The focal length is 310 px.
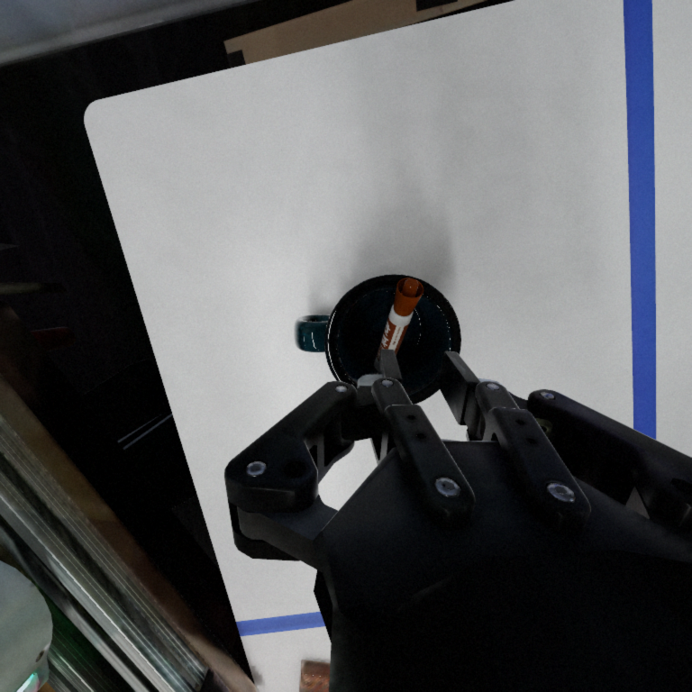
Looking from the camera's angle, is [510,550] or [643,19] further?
[643,19]

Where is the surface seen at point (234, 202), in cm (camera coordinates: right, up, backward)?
(-11.0, 14.2, -30.9)

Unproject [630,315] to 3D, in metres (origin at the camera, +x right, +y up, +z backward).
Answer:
(0.289, 0.031, -0.318)

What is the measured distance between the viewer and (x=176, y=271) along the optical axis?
32.3 cm

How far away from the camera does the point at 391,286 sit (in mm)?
229

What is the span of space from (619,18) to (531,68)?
0.08 metres

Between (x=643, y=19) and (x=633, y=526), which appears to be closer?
(x=633, y=526)

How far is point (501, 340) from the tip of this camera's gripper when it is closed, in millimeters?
199

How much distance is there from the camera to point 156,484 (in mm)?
456

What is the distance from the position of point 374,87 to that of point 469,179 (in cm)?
12.1

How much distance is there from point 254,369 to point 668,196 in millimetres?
440

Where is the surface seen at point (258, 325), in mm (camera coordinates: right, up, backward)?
(-93, 21, -331)

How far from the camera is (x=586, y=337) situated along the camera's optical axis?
32.4 cm

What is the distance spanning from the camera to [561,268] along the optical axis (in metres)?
0.31

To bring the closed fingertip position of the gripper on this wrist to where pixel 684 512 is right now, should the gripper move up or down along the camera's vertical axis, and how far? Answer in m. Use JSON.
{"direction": "down", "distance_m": 0.028}

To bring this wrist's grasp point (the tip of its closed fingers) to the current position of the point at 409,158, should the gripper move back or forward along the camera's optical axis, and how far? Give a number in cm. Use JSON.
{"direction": "forward", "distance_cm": 12.6}

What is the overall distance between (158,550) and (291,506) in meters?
0.46

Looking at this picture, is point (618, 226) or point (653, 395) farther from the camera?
point (653, 395)

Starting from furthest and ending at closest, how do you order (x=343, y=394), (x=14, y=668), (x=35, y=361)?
1. (x=35, y=361)
2. (x=14, y=668)
3. (x=343, y=394)

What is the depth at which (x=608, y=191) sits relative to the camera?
29.8 centimetres

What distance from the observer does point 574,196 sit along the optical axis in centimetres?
30.0

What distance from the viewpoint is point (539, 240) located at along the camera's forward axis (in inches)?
12.11

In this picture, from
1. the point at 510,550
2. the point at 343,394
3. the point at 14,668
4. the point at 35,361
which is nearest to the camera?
the point at 510,550

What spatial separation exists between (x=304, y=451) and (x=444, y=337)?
18.4cm

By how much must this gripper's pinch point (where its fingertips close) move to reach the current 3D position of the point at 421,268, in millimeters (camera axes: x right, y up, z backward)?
(37, 89, -144)

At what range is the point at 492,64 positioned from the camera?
281 mm

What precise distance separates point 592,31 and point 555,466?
0.40 meters
